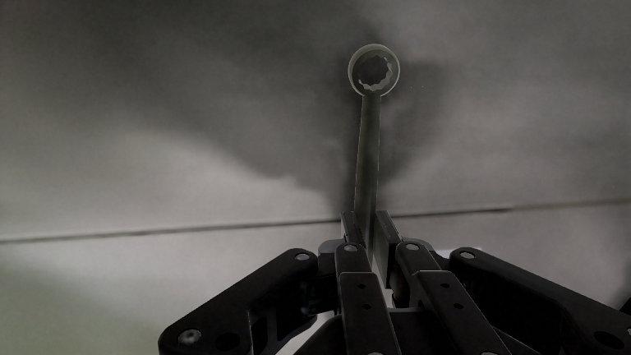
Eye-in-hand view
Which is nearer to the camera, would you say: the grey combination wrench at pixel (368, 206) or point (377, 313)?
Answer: point (377, 313)
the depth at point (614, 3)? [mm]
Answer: 158
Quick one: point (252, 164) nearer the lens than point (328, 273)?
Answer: No.
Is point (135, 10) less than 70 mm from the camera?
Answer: No.
